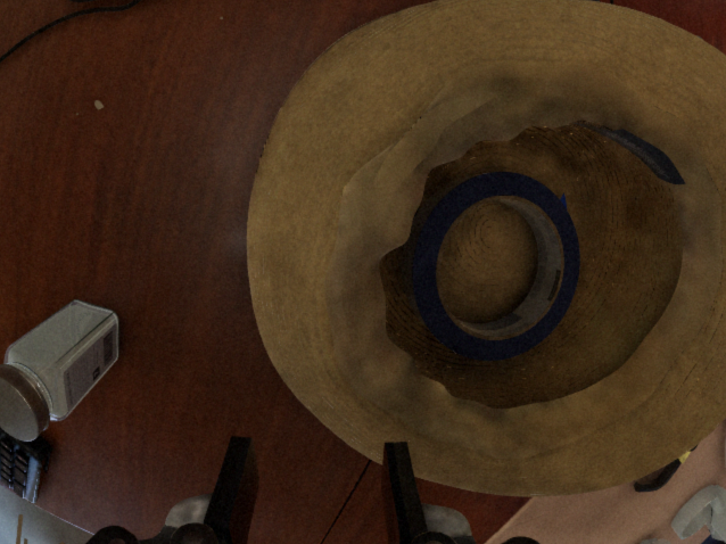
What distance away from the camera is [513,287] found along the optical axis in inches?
10.10

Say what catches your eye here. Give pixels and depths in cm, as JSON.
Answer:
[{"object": "vr controller", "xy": [706, 500], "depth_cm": 36.3}, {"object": "clear bottle", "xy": [71, 332], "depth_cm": 19.8}, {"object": "blue tape roll", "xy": [423, 263], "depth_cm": 20.7}, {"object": "metal lid", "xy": [19, 414], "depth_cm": 14.5}]

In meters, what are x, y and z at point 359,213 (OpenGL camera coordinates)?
(-0.001, 0.019, -0.132)

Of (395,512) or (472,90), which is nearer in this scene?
(395,512)

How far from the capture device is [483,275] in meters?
0.252

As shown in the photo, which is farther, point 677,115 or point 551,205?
point 551,205

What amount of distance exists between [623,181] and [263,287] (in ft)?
0.712

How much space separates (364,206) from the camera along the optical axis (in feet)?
0.427

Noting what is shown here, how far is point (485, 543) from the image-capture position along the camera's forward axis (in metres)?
0.346

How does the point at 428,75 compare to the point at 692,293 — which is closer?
the point at 428,75

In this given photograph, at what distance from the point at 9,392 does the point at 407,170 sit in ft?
0.699

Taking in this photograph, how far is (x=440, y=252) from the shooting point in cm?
20.7

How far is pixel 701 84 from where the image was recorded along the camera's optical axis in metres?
0.118

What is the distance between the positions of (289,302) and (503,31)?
13.6 cm

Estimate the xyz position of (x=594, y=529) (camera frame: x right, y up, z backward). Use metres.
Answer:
(0.287, -0.313, -0.367)

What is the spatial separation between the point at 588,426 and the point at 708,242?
0.380 feet

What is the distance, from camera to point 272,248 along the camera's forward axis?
0.166 m

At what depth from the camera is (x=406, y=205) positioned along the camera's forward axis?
136mm
